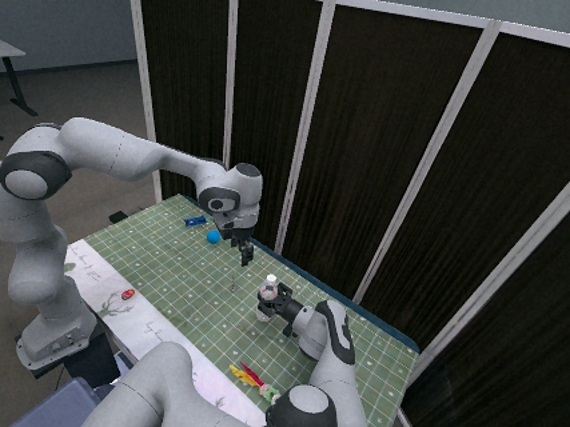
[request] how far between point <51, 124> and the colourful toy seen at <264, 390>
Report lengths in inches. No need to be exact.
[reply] 37 in
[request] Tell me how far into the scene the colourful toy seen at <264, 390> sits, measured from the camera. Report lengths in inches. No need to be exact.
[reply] 37 in
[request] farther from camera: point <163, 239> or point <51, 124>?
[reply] point <163, 239>
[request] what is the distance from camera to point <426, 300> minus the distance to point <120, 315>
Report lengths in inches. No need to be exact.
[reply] 14 in
